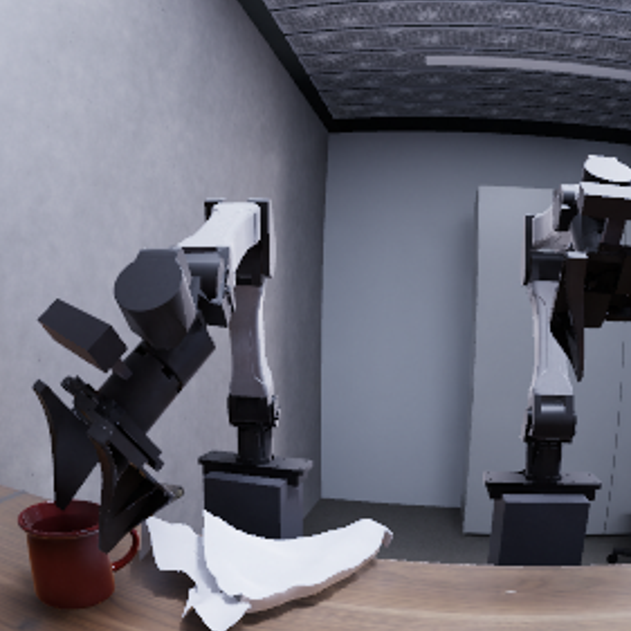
> Could you work out the distance between the point at (x=84, y=421) and the red cup at (x=55, y=535) (cm)?
10.8
> Given the white napkin at (x=270, y=582) and the point at (x=117, y=236), return the one closer to the camera.
white napkin at (x=270, y=582)
> Determine whether the red cup at (x=55, y=535) or the point at (x=214, y=90) is closer to the camera.
red cup at (x=55, y=535)
> Straight-line distance, the point at (x=214, y=90) to the white napkin at (x=270, y=582) (cm)?
167.3
> Depth to the point at (x=481, y=571), please. Answer in cm.
47.0
> Roughly how far is the point at (x=106, y=34) from the point at (x=117, y=236) in the actual scene (cm)?
53.2
